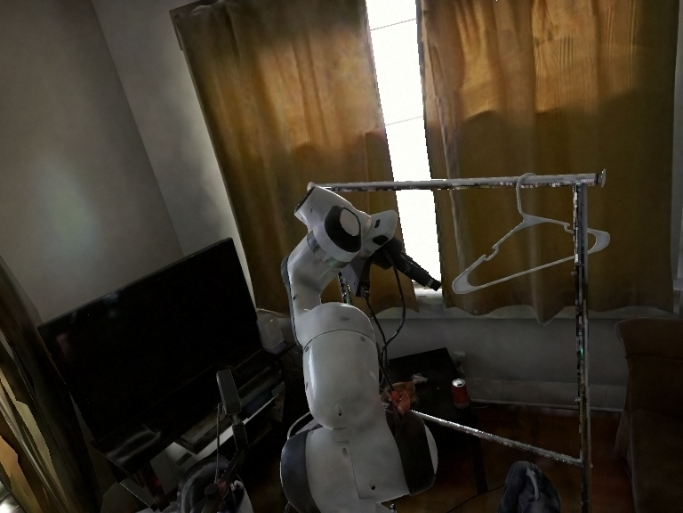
The vector from the metal clothing rack at x=583, y=461 to the white hanger at x=461, y=284 has a length of 0.6 m.
The vector from the spot at pixel x=518, y=8 to the spot at pixel x=149, y=386 has a length of 2.3 m.
The vector from the spot at pixel x=503, y=473 to the spot at pixel x=599, y=17 has a length of 2.0 m.
The vector from the spot at pixel x=428, y=419 to the spot at pixel x=253, y=274 has a length of 1.6 m.
Between the white hanger at x=461, y=284 and the spot at pixel x=253, y=274, the one lying at greater depth is the spot at pixel x=253, y=274.
The distance between the lens and the metal clothing rack at x=583, y=461 is 1.2 m.
From the viewpoint of this photo, the spot at pixel x=149, y=386 is 2.3 m away.
